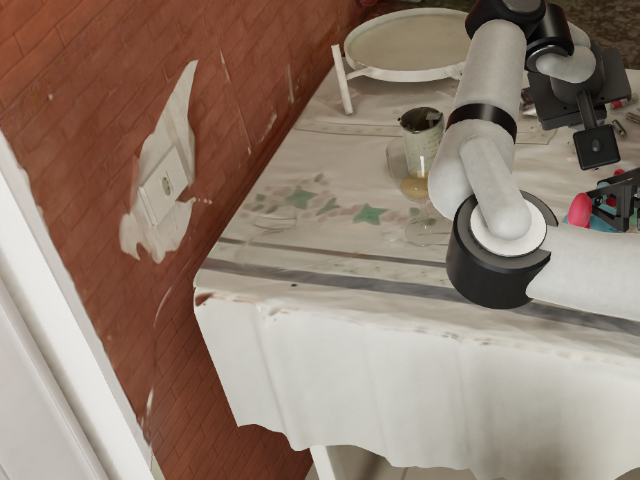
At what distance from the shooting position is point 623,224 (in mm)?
1380

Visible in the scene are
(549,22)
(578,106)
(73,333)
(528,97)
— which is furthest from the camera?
(528,97)

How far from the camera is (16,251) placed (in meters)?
1.471

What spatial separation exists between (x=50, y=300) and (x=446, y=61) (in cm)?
91.1

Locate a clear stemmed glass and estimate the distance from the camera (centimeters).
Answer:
(407, 175), 156.2 centimeters

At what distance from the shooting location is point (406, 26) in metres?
2.152

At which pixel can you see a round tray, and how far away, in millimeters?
[411, 49], 2060 millimeters

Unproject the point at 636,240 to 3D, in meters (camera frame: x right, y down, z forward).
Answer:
(0.258, 0.000, 0.853)

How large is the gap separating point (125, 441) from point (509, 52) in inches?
41.15

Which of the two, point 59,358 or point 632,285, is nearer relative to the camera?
point 632,285

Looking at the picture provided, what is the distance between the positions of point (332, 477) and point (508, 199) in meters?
1.374

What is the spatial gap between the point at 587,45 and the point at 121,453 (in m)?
1.076

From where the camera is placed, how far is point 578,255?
844 mm

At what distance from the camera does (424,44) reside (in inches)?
81.55

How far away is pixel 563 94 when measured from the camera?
1.141m

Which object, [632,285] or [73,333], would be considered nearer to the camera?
[632,285]

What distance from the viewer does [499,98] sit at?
94.4 cm

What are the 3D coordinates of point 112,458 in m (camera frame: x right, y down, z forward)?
(-0.364, 0.383, 1.797)

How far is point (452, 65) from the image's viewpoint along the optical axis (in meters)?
1.949
